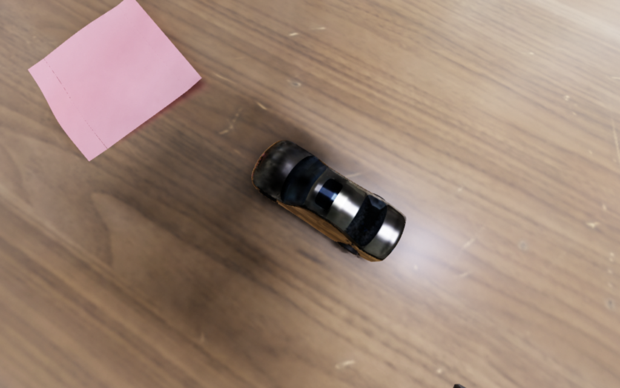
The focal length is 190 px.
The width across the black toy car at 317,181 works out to 2.8 cm.
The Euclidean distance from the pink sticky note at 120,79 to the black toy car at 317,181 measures 13.3 cm.
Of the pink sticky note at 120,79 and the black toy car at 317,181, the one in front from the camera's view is the black toy car.
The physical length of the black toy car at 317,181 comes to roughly 7.2 cm.
